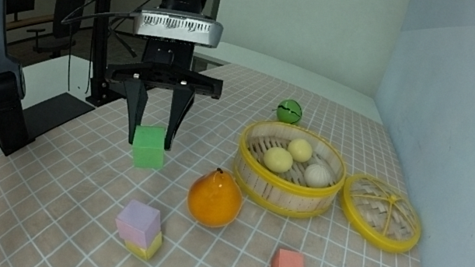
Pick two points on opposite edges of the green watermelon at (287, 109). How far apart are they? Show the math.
True size ≈ 7.6 cm
Opposite edges: (280, 102), (298, 122)
Size in the image = √((298 − 280)² + (122 − 102)²) = 27 px
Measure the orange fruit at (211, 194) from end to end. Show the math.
True size ≈ 7.6 cm
Opposite edges: (199, 176), (229, 223)
Size in the image = √((229 − 199)² + (223 − 176)²) = 56 px
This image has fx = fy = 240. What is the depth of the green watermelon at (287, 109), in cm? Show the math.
Depth = focal length × true size / size in the image = 240 × 7.6 / 27 = 67.6 cm
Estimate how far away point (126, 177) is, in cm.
37.1
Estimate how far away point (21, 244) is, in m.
0.216
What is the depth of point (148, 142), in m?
0.237
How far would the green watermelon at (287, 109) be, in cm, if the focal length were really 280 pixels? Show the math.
Depth = focal length × true size / size in the image = 280 × 7.6 / 27 = 78.8 cm
